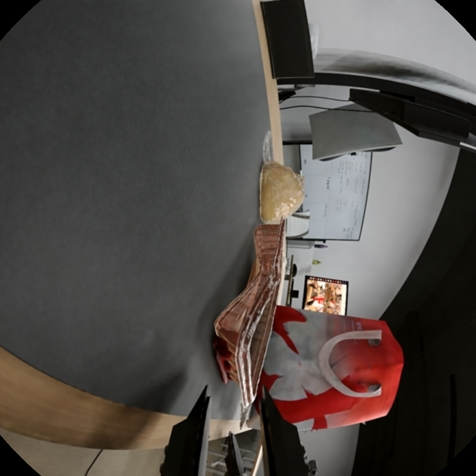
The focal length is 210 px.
Prompt: Exercise: find the lateral displacement from the fingertips to the tied clear plastic bag at (282, 181).
Response: 5.6 cm right, approximately.

Prompt: Which way and how far, on each of its three axes, should the hand travel to reach the clear plastic takeout box at (255, 325)?
Response: To get to the clear plastic takeout box at (255, 325): 1.2 cm right, 2.4 cm up and 2.9 cm forward.

Prompt: Align with the spot at pixel (205, 144): left or right?
Response: That's left.

Prompt: The spot at pixel (234, 455): how do the jaws need to move on all three axes to get there?
Response: Move 0.3 cm left, 15.8 cm down and 1.5 cm forward.

